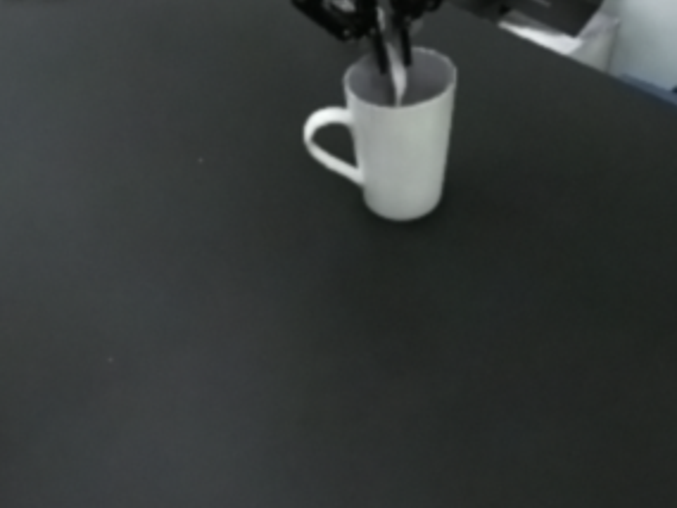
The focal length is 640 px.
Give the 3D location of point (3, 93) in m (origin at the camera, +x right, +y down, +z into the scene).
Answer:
(-0.441, -0.210, 0.779)

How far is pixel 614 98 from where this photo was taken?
0.659 meters

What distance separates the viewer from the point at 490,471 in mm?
426

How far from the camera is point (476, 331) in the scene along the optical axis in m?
0.495

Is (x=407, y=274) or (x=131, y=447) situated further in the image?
(x=407, y=274)

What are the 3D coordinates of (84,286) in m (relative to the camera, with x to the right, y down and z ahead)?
(-0.230, 0.029, 0.551)

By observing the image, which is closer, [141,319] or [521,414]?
[521,414]

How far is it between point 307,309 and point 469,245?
0.479 ft

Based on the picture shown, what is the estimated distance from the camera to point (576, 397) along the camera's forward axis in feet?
1.496

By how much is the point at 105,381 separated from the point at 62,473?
0.243 feet

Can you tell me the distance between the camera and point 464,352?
1.586 ft

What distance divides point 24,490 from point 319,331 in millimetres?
240

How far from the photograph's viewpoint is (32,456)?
1.471 ft

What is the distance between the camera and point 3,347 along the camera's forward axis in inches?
20.20

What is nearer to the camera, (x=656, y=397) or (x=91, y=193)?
(x=656, y=397)

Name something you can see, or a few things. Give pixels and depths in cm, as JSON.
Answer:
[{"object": "white mug", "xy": [407, 148], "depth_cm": 50.2}]

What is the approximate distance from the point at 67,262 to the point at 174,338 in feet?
0.489

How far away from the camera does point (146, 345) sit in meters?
0.505
